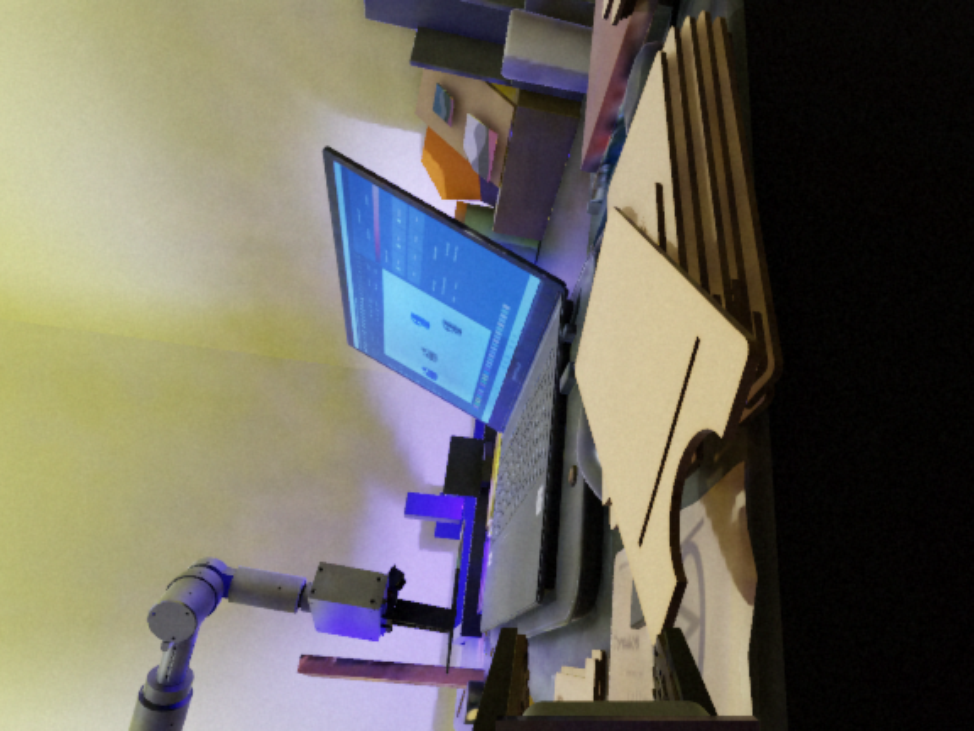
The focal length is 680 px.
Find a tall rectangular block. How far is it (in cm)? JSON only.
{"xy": [548, 114], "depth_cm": 78.6}
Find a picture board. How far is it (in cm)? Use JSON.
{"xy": [470, 122], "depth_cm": 83.3}
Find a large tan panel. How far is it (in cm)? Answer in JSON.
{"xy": [648, 410], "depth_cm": 21.7}
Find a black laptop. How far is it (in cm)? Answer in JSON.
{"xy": [410, 295], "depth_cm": 68.0}
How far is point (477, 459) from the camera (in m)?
1.131
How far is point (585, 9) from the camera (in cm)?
68.2
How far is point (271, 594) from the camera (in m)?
0.825
